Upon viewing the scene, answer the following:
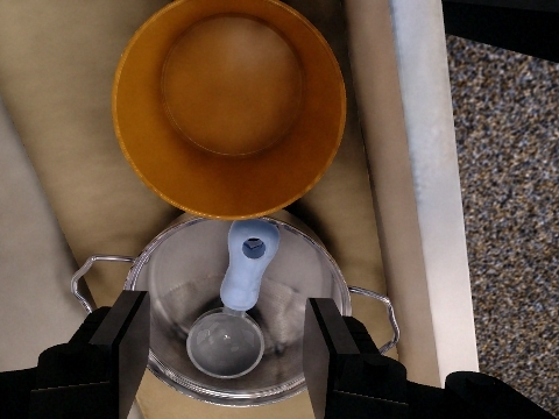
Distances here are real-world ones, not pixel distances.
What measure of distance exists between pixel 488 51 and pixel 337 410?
661mm

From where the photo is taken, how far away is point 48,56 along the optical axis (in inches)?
8.72

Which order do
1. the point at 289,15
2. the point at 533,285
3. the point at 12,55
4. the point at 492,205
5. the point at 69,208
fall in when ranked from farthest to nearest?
the point at 533,285
the point at 492,205
the point at 69,208
the point at 12,55
the point at 289,15

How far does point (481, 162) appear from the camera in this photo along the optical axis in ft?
2.352

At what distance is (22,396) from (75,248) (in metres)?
0.168

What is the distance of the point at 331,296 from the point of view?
26.5 centimetres

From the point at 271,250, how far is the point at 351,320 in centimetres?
9.3

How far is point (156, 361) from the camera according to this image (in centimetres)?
25.3

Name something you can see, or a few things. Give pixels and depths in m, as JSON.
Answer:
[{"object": "utensil", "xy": [214, 347], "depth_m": 0.272}, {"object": "orange bowl", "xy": [257, 135], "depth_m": 0.236}]

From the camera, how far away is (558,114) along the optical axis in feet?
2.291

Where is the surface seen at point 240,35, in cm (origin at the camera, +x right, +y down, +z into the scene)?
(-1.6, -6.9, 21.9)

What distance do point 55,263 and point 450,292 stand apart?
0.168 m

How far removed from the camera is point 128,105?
19.6 cm

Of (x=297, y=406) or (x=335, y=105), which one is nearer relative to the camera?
(x=335, y=105)

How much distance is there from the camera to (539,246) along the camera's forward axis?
767 millimetres

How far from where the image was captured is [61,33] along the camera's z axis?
21.8cm

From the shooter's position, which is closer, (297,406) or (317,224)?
(317,224)

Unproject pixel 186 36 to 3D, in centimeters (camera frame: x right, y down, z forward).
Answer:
(-3.7, -6.9, 21.8)
